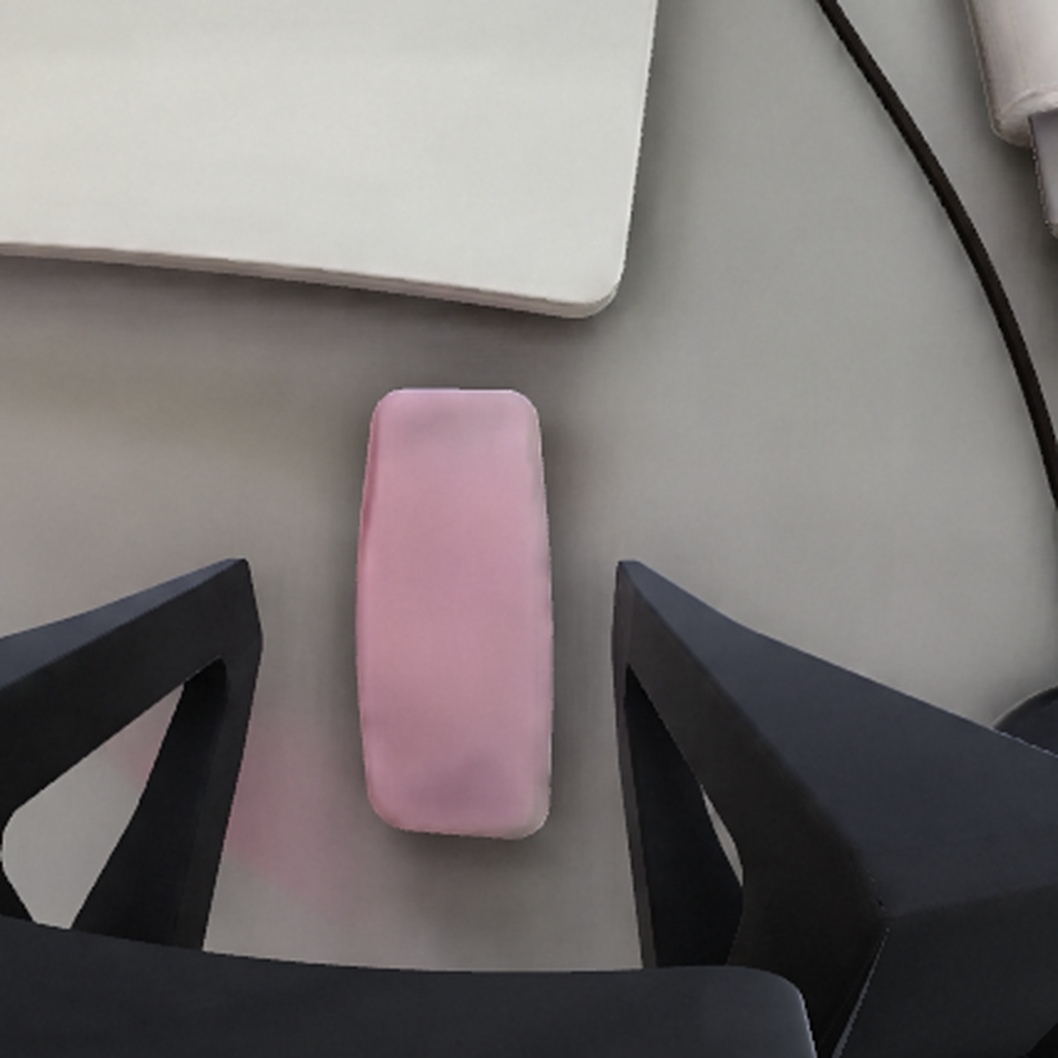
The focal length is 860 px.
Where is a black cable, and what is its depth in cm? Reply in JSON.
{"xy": [957, 222], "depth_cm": 12.8}
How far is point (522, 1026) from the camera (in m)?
0.029
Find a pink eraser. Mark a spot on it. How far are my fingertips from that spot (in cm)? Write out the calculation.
Where the fingertips would meet: at (431, 603), depth ≈ 11.2 cm
Pink eraser: at (448, 545), depth ≈ 11.1 cm
Ahead = object depth - fingertip depth = 11.1 - 11.2 = -0.1 cm
Right of the fingertips ≈ 0.2 cm
Down from the fingertips ≈ -0.8 cm
Straight-line distance = sqrt(ahead^2 + right^2 + down^2) = sqrt((-0.1)^2 + 0.2^2 + (-0.8)^2) = 0.8 cm
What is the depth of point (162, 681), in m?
0.081
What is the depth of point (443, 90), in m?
0.116
